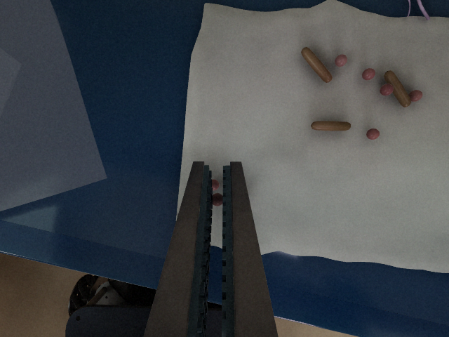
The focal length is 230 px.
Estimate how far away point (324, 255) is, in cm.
13.3
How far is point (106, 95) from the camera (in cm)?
13.1
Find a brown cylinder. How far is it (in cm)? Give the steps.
Position in the image: (397, 86)
Opposite edges: (387, 71), (408, 106)
Span in the image = √((408 − 387)² + (106 − 71)²) = 41 px
Physical span ≈ 2.2 cm
Depth = focal length × physical span ÷ span in the image = 230 × 2.2 ÷ 41 = 12.3 cm
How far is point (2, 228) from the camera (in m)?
0.13
